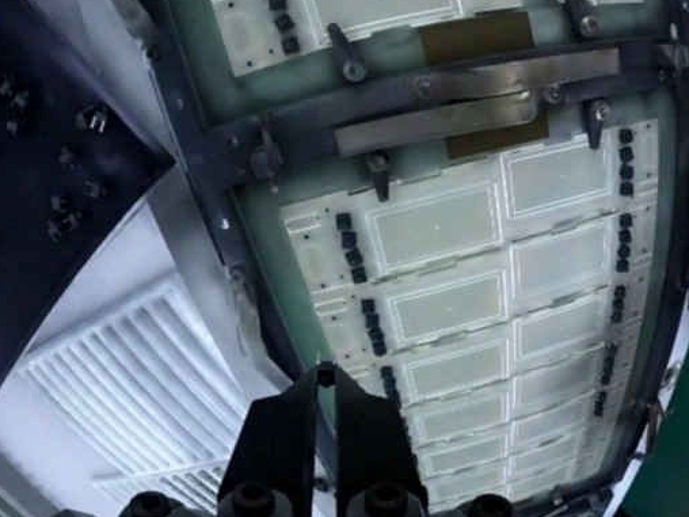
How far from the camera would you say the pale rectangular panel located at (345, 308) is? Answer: 189 millimeters.
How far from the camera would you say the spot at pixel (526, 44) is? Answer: 137 millimeters.
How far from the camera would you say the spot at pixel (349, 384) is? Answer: 91 millimeters.
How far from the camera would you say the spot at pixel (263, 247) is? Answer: 176 millimeters.
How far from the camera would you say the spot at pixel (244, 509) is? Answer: 42 millimeters.
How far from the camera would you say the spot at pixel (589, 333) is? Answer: 204 millimeters.
